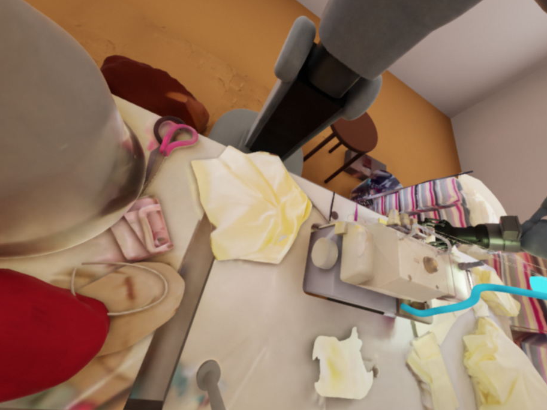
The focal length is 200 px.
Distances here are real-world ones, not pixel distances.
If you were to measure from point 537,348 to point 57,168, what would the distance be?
1.48 meters

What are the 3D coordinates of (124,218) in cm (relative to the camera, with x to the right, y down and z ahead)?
(-26.8, 2.2, 37.2)

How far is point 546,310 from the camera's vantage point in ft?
2.56

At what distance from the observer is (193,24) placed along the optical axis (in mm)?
1458

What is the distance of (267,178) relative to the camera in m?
0.51

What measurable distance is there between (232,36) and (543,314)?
2.42 m

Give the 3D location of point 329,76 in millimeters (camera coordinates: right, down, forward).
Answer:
(140, -316, 472)

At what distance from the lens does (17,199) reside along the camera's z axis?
0.658 ft

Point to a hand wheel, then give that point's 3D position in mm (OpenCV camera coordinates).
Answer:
(321, 252), at (108, 103, 445)

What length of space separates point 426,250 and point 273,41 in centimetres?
213.8

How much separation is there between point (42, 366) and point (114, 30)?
1726mm

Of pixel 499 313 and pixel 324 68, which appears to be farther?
pixel 499 313

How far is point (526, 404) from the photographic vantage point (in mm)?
568

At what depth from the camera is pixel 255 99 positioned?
149.2 centimetres

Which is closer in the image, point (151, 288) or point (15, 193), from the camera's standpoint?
point (15, 193)

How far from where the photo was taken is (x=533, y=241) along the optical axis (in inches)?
18.62

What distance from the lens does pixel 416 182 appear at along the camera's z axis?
2.06 m
